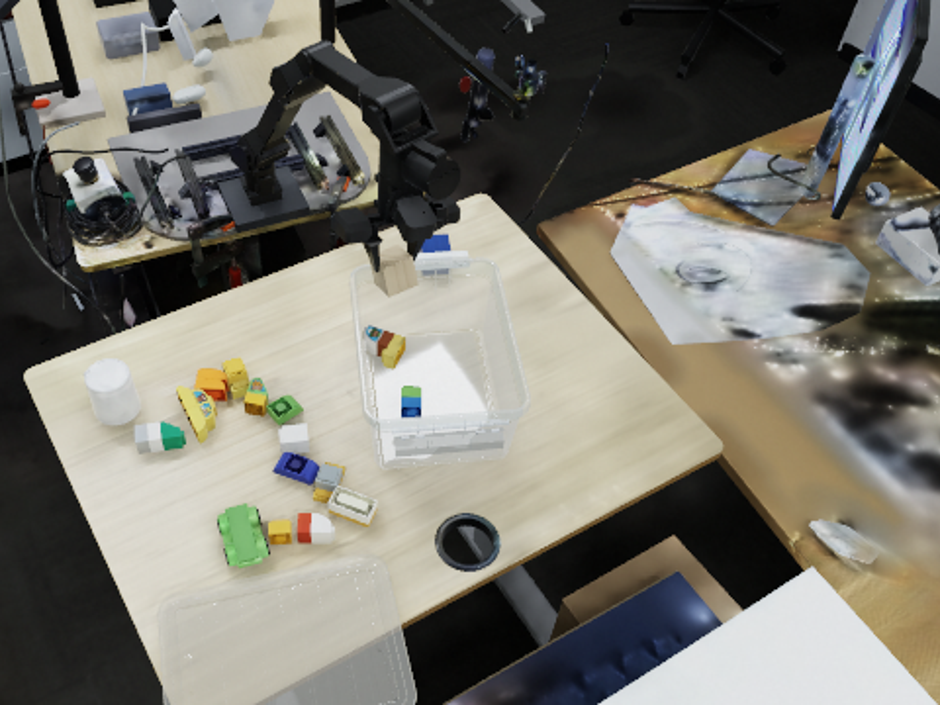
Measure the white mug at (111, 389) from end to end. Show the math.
Actual size ~ 10.6 cm
Opposite edges: (101, 360), (123, 424)
Size in the image = sqrt((123 - 101)**2 + (424 - 360)**2) = 68 px
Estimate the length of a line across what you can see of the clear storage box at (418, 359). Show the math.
Actual size ~ 24.0 cm
Opposite edges: (358, 366), (518, 350)
Size in the image = sqrt((518 - 358)**2 + (366 - 350)**2) = 161 px
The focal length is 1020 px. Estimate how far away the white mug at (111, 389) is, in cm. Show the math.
Distance = focal length * actual size / size in the image = 1020 * 10.6 / 68 = 159.0 cm
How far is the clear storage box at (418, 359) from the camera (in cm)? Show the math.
Distance = focal length * actual size / size in the image = 1020 * 24.0 / 161 = 152.0 cm
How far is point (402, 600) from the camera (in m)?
1.417
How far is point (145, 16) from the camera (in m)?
2.221
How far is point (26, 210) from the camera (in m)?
3.080
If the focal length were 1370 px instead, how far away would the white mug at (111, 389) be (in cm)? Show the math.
Distance = focal length * actual size / size in the image = 1370 * 10.6 / 68 = 213.6 cm
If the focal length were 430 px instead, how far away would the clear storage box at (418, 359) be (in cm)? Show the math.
Distance = focal length * actual size / size in the image = 430 * 24.0 / 161 = 64.1 cm
